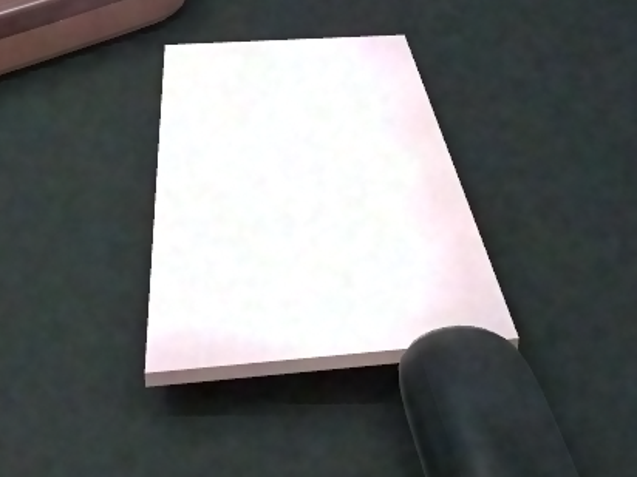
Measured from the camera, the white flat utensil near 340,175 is two hundred seventy-three millimetres away.
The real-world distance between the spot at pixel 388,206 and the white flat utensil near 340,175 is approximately thirteen millimetres.
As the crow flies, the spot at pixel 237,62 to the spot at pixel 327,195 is fifty-two millimetres.
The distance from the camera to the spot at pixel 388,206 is two hundred sixty-five millimetres.
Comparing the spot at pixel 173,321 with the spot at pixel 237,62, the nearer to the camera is the spot at pixel 173,321.
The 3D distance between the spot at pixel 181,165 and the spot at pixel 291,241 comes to thirty-one millimetres.
